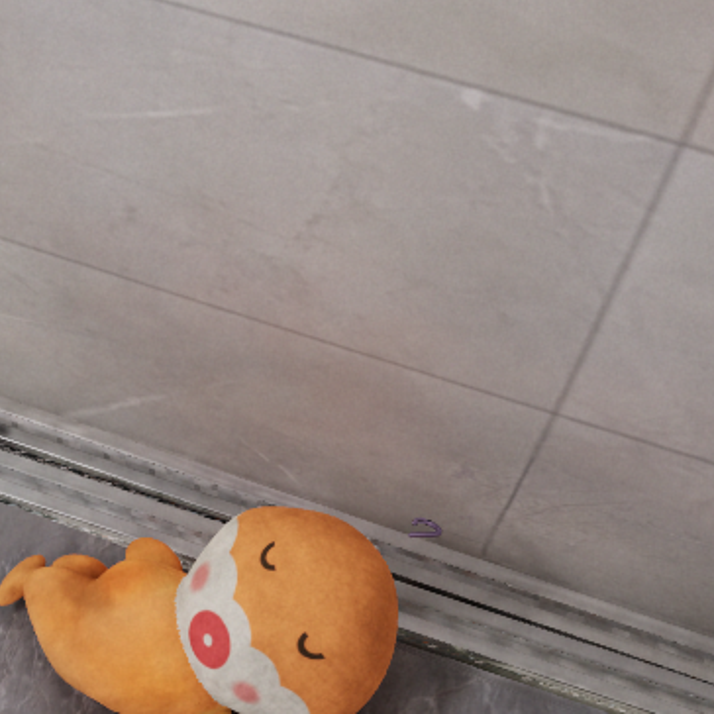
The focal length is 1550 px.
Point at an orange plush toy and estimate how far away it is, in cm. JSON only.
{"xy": [153, 634], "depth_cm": 88.1}
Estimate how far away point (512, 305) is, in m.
0.77
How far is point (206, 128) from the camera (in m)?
0.73
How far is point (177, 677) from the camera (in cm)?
87.3
